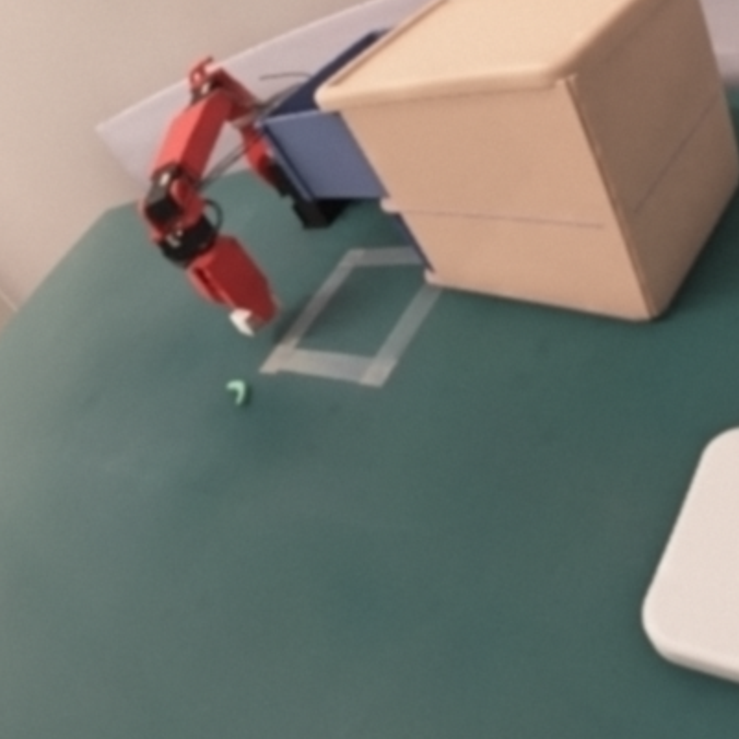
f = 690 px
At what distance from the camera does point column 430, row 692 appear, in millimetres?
259 mm.
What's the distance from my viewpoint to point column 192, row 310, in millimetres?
626 mm.
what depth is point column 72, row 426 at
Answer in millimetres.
609 mm.
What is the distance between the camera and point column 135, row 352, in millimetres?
635 mm.
